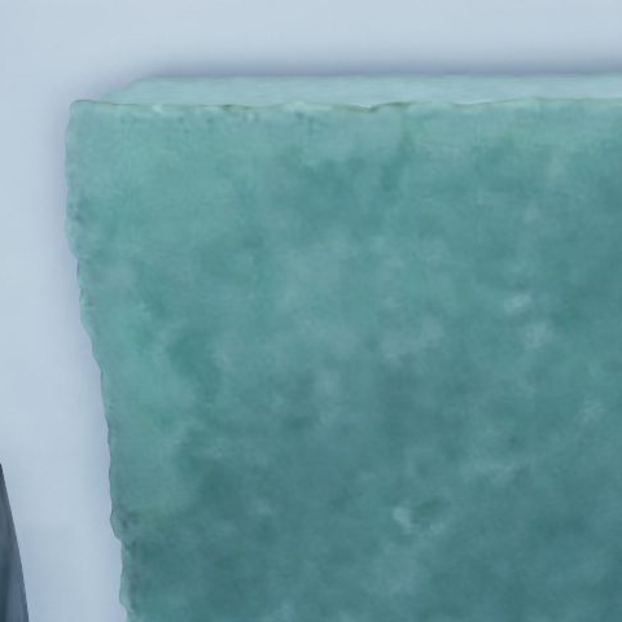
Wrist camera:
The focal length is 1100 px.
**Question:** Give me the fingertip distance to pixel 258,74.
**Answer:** around 48 mm

